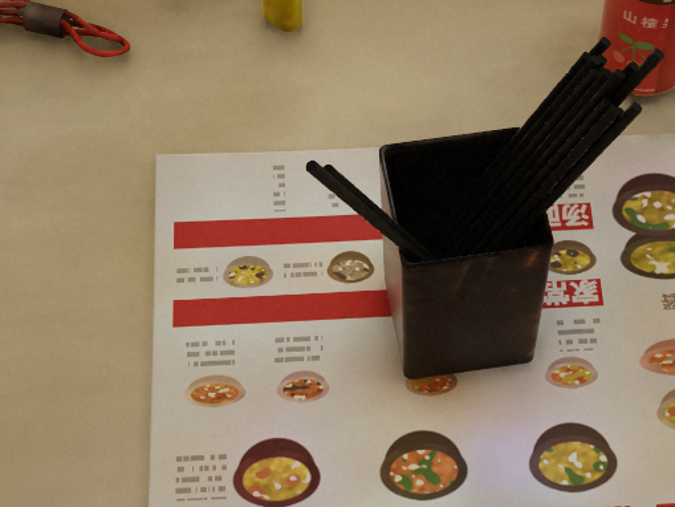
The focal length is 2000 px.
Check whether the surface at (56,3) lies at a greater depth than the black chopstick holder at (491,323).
yes
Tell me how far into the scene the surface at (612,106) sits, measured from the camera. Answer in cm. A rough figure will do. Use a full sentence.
From the lens, the surface at (612,106) is about 106 cm away.
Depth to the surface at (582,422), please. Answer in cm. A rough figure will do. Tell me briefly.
The surface at (582,422) sits 120 cm from the camera.
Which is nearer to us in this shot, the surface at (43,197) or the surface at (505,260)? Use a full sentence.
For the surface at (43,197) versus the surface at (505,260), closer to the camera is the surface at (505,260).
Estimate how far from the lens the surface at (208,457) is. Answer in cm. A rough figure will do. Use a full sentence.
From where the picture was taken, the surface at (208,457) is about 119 cm away.
